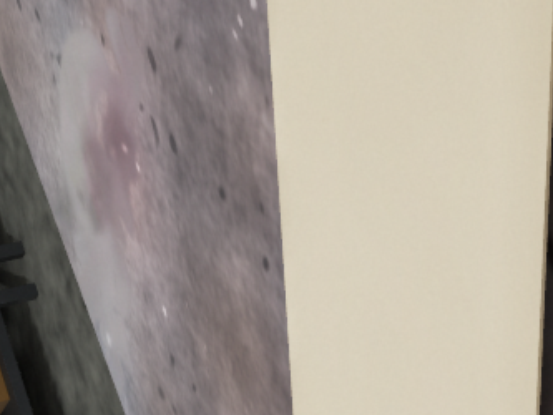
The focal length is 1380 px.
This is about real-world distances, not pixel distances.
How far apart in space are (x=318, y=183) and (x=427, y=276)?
49 mm

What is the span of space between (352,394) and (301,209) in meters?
0.05

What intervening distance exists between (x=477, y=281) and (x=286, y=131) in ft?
0.27

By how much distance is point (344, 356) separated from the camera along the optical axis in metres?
0.37

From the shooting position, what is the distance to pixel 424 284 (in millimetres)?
325

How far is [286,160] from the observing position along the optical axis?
1.204 feet

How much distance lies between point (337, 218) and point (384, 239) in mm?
21

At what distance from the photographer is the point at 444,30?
296mm

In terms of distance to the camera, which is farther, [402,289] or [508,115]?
[402,289]

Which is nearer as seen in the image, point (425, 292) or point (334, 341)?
point (425, 292)

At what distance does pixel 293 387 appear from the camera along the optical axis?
392mm

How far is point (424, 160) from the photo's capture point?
0.31 meters

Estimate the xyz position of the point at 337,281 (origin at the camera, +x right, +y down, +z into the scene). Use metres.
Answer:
(0.016, 0.019, 0.362)

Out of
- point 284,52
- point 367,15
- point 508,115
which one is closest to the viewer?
point 508,115

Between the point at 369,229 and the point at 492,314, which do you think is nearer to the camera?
the point at 492,314

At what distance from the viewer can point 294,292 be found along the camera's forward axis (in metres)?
0.38

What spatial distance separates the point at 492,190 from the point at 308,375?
0.373ft

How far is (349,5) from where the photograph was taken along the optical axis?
0.33 meters

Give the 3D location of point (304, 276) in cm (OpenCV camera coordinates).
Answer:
(0.8, 1.9, 37.4)

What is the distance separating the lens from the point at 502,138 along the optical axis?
0.28 meters

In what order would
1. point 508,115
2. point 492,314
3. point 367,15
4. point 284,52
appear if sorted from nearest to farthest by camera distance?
point 508,115 < point 492,314 < point 367,15 < point 284,52

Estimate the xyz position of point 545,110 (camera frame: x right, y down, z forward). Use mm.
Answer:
(52, -19, 263)

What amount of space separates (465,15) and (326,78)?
0.210 feet
